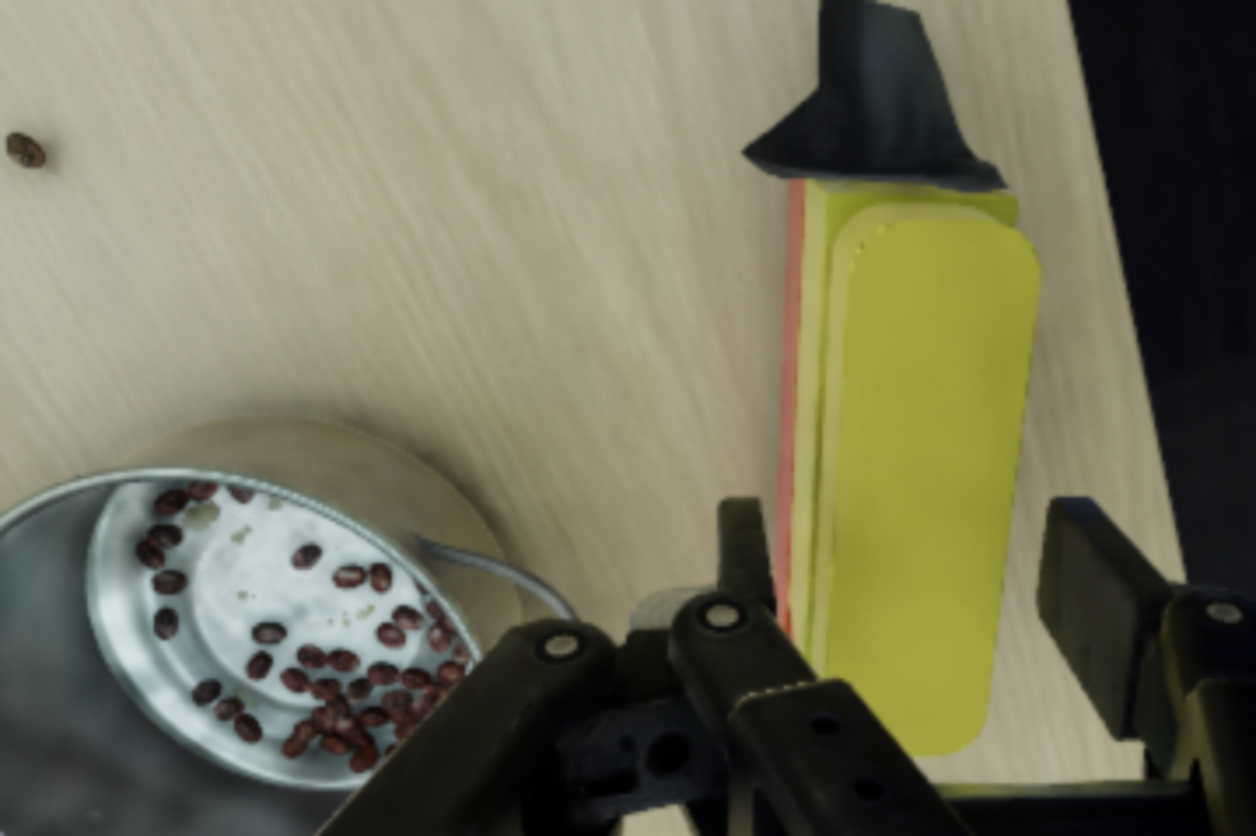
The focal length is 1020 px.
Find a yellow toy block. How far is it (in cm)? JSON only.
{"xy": [879, 201], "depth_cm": 16.4}
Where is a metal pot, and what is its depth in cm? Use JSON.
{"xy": [50, 736], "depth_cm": 24.6}
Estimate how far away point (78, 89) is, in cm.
22.5
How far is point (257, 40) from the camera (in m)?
0.223
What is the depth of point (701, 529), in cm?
26.7
